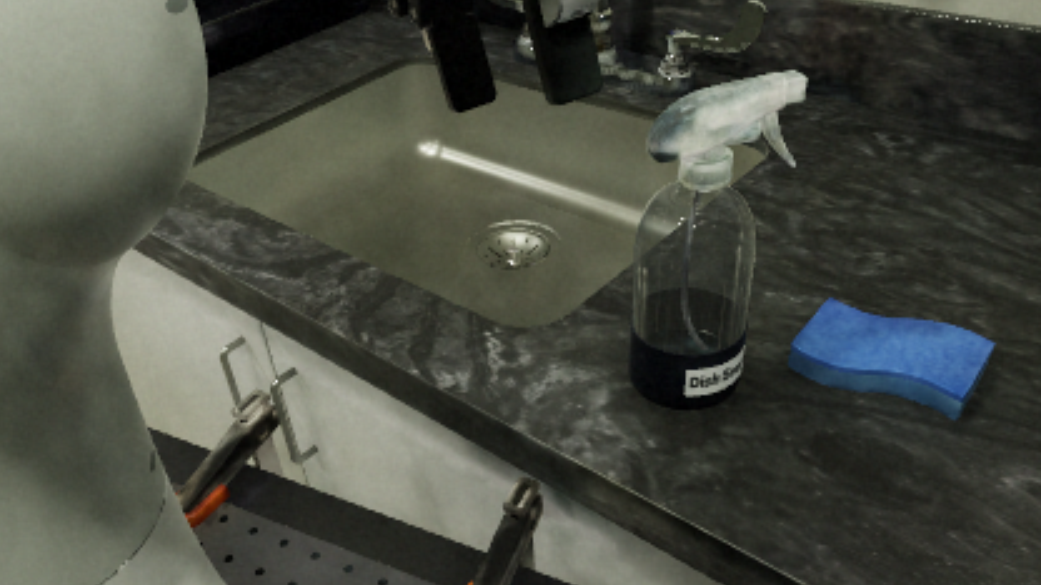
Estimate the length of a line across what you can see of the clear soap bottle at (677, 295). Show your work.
True span ≈ 7.1 cm
Edge pixels: (633, 293), (747, 300)
Apparent span = √((747 − 633)² + (300 − 293)²) = 114 px
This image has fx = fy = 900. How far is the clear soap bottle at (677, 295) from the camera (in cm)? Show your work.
Distance from the camera = focal length × true span / apparent span = 900 × 7.1 / 114 = 56.1 cm
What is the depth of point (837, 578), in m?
0.50
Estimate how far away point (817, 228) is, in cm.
77.6
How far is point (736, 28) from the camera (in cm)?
93.0
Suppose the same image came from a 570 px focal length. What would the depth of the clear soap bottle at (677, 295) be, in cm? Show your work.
Distance from the camera = focal length × true span / apparent span = 570 × 7.1 / 114 = 35.5 cm
